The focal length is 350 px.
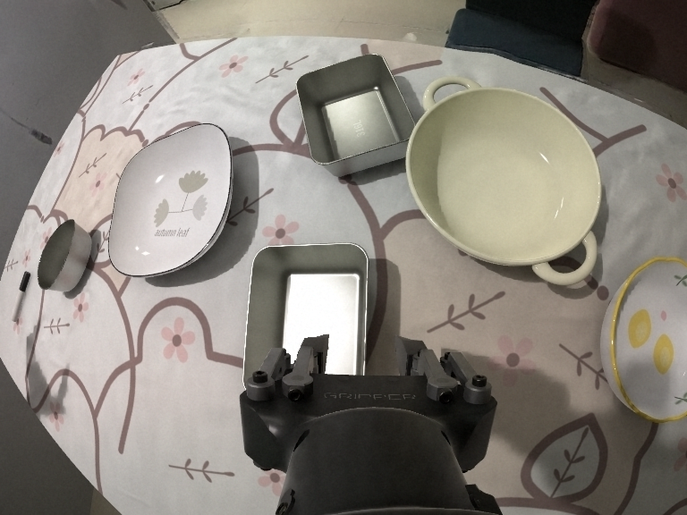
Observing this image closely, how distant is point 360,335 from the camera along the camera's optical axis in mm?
295

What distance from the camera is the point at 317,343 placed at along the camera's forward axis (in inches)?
7.16

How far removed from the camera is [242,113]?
40.9cm

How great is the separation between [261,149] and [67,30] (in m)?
0.891

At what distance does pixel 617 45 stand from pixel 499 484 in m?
1.745

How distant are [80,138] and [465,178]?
2.258 feet

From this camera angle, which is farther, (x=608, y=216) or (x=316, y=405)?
(x=608, y=216)

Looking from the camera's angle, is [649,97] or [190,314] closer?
[190,314]

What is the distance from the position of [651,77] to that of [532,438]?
6.115 feet

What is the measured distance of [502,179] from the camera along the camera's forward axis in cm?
30.3

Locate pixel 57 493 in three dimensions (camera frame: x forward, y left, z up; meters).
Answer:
(0.868, 1.230, -1.018)

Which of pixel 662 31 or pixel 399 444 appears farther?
pixel 662 31

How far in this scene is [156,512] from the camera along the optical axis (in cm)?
28.5

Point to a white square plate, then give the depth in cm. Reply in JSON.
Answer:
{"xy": [179, 169], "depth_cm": 39.9}

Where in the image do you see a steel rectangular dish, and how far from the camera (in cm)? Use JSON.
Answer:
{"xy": [376, 118], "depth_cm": 35.9}

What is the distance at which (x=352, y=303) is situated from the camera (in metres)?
0.307

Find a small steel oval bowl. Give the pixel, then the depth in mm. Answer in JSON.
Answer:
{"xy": [65, 274], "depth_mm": 370}

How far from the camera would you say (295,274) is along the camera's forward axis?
1.074 feet

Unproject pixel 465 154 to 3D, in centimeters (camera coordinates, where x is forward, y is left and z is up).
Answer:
(31.8, -12.1, 10.2)

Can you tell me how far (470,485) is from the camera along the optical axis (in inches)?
2.40

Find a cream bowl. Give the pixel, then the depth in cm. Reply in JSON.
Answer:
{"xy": [493, 173], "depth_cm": 30.6}
